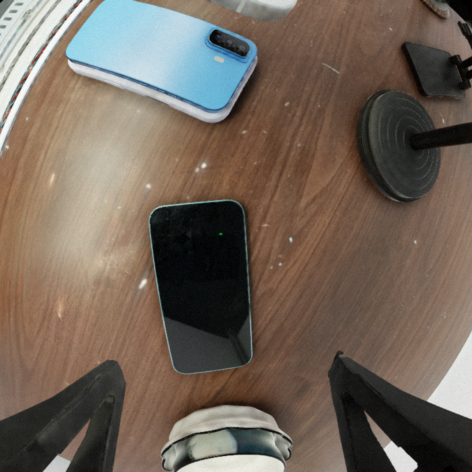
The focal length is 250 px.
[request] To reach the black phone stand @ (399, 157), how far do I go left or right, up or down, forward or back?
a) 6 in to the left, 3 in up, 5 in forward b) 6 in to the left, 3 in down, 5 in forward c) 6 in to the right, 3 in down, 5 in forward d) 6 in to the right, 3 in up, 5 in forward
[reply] d) 6 in to the right, 3 in up, 5 in forward
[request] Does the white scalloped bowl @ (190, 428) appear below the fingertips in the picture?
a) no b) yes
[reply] b) yes
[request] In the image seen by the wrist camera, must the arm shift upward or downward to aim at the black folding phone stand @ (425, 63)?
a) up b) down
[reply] a) up
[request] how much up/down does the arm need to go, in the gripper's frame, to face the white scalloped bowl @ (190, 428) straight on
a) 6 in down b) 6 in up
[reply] a) 6 in down
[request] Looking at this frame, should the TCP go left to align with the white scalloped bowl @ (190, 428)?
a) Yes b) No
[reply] a) Yes
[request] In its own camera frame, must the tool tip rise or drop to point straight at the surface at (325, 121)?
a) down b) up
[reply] b) up
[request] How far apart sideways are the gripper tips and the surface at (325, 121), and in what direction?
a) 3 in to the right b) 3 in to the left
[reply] a) 3 in to the right
